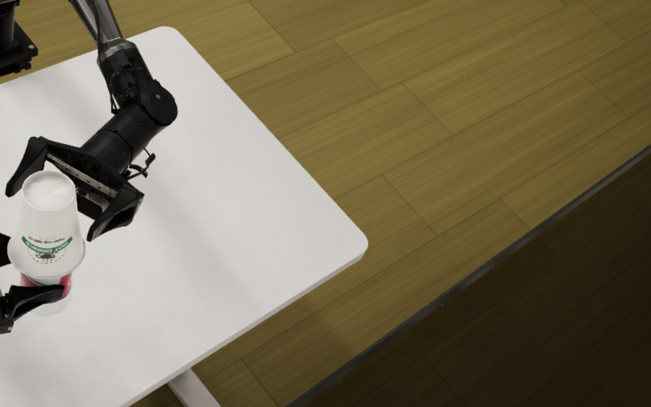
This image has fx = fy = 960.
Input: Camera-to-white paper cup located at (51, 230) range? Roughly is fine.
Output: ~1.1 m
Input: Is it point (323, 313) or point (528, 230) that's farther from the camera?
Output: point (528, 230)
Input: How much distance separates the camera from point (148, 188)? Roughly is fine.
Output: ~1.6 m
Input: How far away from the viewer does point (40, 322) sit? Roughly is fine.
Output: ~1.4 m
